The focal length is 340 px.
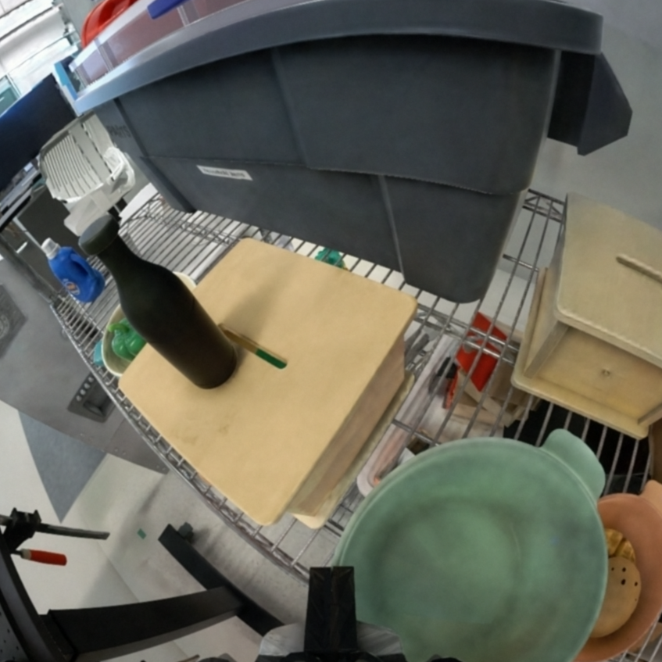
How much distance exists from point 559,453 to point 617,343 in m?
0.096

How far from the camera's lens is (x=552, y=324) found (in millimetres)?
194

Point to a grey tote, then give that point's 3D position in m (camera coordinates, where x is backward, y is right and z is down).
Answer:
(359,88), at (-0.155, 0.015, -0.137)

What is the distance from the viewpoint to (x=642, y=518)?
13.9 cm

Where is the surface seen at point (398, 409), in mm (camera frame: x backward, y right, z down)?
(-265, 55, 64)

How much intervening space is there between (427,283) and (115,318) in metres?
0.332

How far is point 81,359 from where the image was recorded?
1.945 feet

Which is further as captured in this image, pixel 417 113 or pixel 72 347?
pixel 72 347

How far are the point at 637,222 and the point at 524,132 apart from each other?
0.173 m

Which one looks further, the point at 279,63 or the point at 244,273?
the point at 244,273

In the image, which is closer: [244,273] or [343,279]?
[343,279]

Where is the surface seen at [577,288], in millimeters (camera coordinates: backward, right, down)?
(-173, 157, -30)

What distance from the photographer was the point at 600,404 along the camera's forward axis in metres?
0.218

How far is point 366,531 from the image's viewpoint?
0.130m

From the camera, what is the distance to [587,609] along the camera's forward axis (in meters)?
0.075

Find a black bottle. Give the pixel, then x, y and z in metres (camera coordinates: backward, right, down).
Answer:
(173, 320), at (-0.135, -0.068, -0.005)

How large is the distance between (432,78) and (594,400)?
27.0 cm

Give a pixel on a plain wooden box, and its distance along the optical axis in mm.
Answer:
(638, 343), 143 mm

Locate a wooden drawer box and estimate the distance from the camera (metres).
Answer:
[330,335], 0.187 metres

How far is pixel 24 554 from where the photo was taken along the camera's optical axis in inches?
10.55

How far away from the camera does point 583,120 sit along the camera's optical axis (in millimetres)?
168
